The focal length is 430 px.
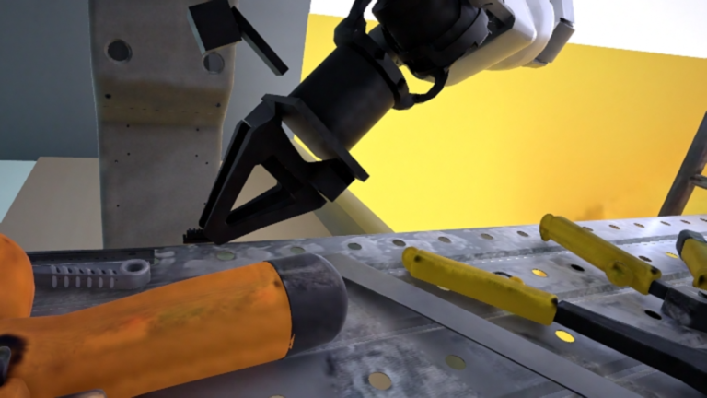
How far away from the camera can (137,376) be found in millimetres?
167

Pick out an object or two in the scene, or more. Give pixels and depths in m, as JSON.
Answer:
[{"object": "grey utility knife handle", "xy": [95, 272], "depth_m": 0.250}, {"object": "yellow handled cutters", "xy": [637, 274], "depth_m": 0.349}, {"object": "grey flat metal strip", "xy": [471, 326], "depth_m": 0.249}, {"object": "black blade slider", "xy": [191, 239], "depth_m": 0.283}]

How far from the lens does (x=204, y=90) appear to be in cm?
63.3

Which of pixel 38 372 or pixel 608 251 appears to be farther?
pixel 608 251

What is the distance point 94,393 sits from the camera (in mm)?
151

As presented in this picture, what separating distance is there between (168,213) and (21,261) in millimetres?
567

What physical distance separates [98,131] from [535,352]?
0.662 metres

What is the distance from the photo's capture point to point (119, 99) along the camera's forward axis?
0.607 m

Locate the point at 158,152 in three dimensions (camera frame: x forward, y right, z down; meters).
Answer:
(0.691, -0.315, -0.075)

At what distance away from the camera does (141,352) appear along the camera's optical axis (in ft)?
0.545

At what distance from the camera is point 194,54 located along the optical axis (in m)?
0.602

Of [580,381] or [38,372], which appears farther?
[580,381]

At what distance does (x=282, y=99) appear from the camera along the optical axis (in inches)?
10.64

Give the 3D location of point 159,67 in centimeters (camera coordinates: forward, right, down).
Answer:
(59.0, -26.8, -18.2)

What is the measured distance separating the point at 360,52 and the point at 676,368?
269 millimetres

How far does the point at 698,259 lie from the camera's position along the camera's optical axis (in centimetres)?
39.2

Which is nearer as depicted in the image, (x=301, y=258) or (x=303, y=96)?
(x=301, y=258)

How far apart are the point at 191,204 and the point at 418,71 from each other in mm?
552
